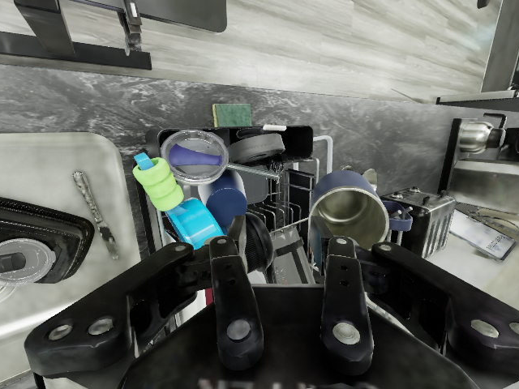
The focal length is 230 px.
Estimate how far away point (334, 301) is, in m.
0.065
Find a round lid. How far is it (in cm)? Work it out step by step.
Pixel: (13, 270)
Edges: (17, 238), (17, 286)
Size in the image = 286 - 238 = 48 px
Actual size ≈ 8.9 cm
Distance from the camera = focal length × actual size / size in the image = 230 × 8.9 / 48 = 42.6 cm
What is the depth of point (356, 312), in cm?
6.1
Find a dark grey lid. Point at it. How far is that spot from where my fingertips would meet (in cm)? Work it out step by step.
Where the fingertips would meet: at (277, 228), depth ≈ 15.8 cm
Dark grey lid: at (259, 143), depth ≈ 29.8 cm
Ahead = object depth - fingertip depth = 29.8 - 15.8 = 14.0 cm
Right of the fingertips ≈ -1.8 cm
Down from the fingertips ≈ -9.0 cm
Distance = √(ahead² + right² + down²) = √(14.0² + (-1.8)² + (-9.0)²) = 16.7 cm
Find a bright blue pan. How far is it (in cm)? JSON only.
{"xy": [192, 228], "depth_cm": 27.6}
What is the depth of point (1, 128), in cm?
30.7
